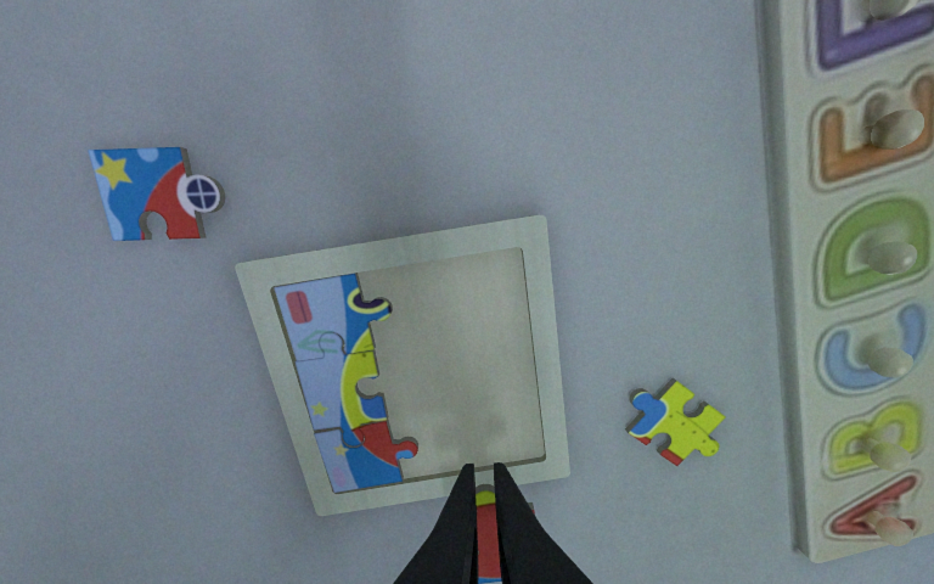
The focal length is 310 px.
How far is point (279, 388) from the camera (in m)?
0.12
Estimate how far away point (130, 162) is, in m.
0.10
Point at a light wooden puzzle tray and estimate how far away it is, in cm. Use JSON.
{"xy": [468, 352], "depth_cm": 11.8}
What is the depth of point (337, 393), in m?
0.12
